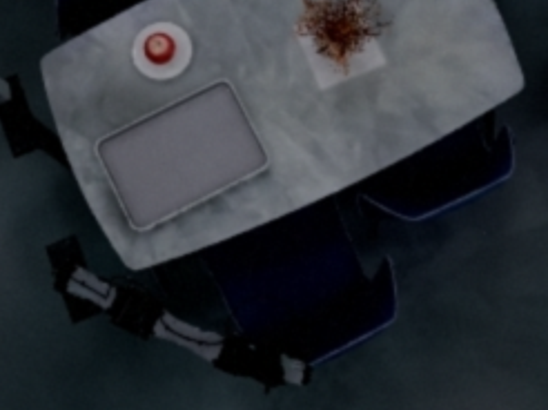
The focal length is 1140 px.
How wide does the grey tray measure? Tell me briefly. 0.9 feet
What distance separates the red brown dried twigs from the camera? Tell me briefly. Maybe 9.7 feet.
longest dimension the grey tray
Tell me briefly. around 1.3 feet
